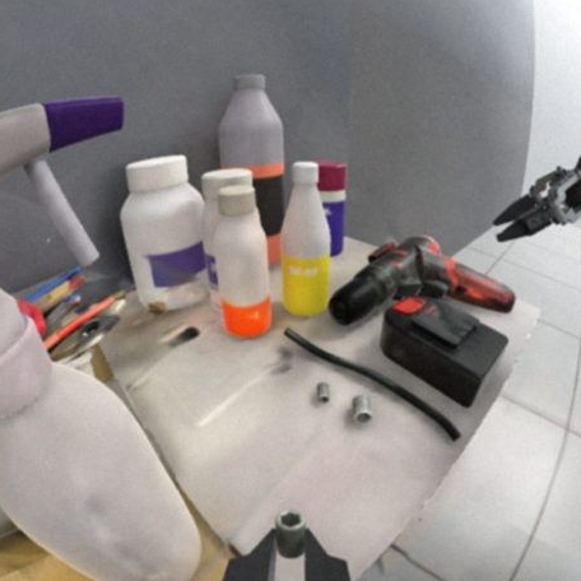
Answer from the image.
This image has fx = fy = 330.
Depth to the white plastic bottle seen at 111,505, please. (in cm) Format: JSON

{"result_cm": 8.1}

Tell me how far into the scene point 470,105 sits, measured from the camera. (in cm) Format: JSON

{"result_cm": 94.7}

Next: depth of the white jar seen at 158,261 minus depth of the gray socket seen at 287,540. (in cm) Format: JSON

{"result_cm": 23.3}

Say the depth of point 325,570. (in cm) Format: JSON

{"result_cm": 7.1}

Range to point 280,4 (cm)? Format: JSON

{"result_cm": 38.3}

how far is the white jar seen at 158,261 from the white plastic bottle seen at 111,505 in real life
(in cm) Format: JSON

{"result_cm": 28.3}

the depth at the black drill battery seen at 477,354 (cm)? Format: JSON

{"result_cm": 23.1}

